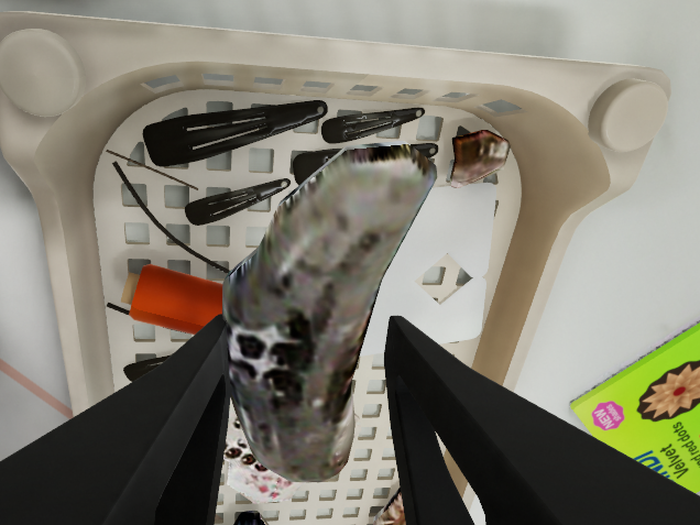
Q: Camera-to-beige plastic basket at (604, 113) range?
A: approx. 5.7 inches
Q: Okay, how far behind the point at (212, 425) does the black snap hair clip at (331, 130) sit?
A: approx. 2.6 inches
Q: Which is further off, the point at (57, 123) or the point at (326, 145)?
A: the point at (326, 145)
